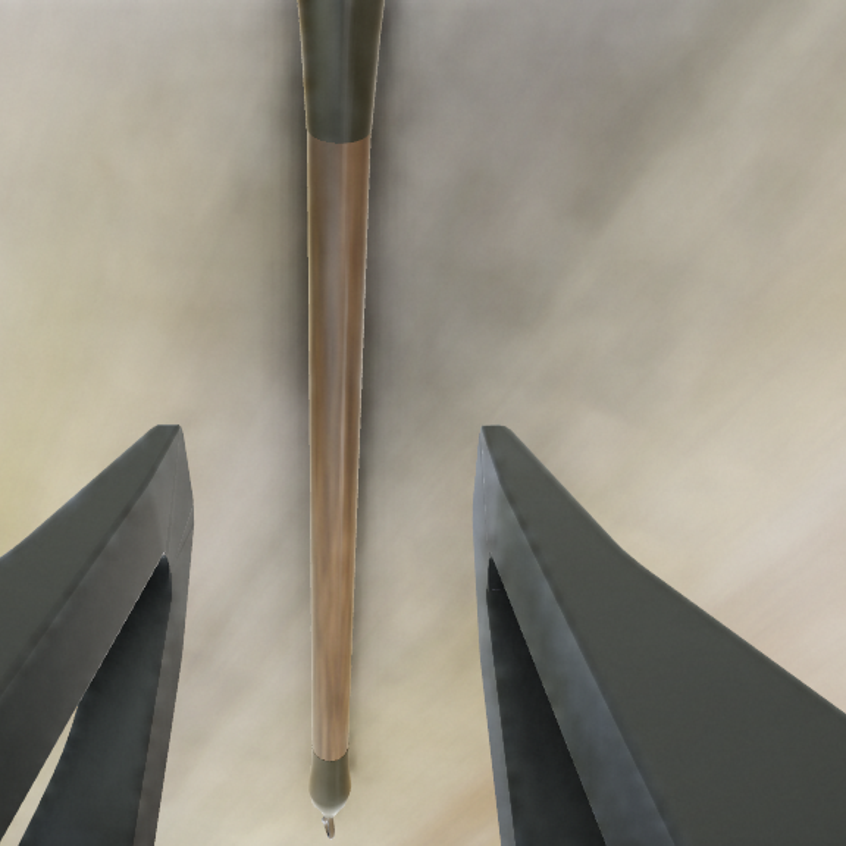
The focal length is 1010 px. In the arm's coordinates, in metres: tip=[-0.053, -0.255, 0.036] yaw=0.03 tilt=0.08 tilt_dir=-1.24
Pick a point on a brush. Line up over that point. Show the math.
Brush: pixel (341, 113)
Where the gripper would land: (332, 304)
Gap right in the image ≈ 0.002 m
Gap up in the image ≈ 0.028 m
Image right, in the arm's axes = (cos(yaw), sin(yaw)) = (cos(0.03), sin(0.03)) = (1.000, 0.030)
Image up, in the arm's axes = (-sin(yaw), cos(yaw)) = (-0.030, 1.000)
Move = gap right × image right + gap up × image up = 0.002 × (1.000, 0.030) + 0.028 × (-0.030, 1.000) = (0.001, 0.028) m
Goal = tip + move = (-0.053, -0.255) + (0.001, 0.028) = (-0.052, -0.227) m
Distance to move = √(0.001² + 0.028²) = 0.028 m
Lined up before the move (within 0.02 m)? 0.028 ≥ 0.02, so no
